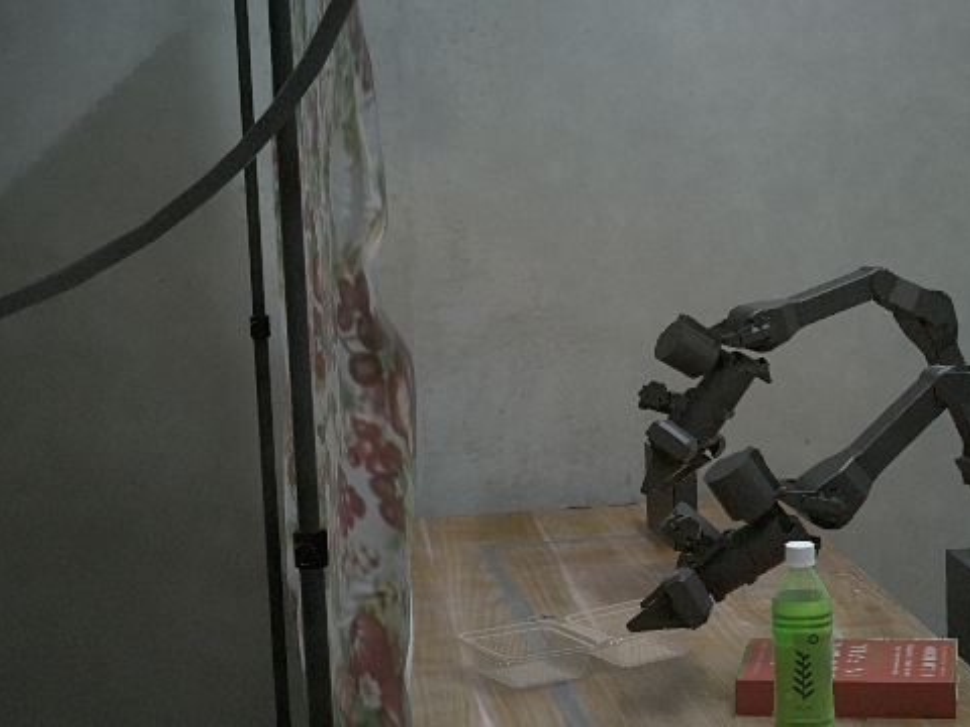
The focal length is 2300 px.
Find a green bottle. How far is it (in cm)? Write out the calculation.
Pixel: (795, 618)
Edge pixels: (774, 647), (832, 646)
Apparent size = √((832 - 774)² + (647 - 646)²) = 58 px
Real size ≈ 5.9 cm
Distance from the camera = focal length × real size / apparent size = 2300 × 5.9 / 58 = 234.0 cm
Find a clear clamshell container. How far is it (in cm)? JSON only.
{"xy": [538, 643], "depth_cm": 272.6}
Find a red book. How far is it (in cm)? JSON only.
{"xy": [904, 669], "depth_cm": 248.4}
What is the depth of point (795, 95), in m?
3.538
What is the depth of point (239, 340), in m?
3.476
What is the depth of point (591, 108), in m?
3.499
